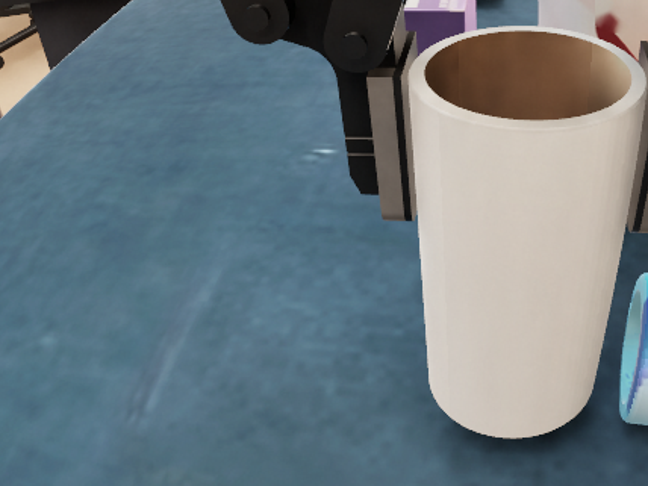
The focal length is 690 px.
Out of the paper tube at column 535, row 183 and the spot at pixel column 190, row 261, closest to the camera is the paper tube at column 535, row 183.
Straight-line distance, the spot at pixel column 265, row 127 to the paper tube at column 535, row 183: 24.0 cm.
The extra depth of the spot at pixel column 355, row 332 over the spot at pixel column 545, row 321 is 9.0 cm.
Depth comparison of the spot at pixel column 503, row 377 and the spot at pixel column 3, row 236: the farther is the spot at pixel column 3, row 236.
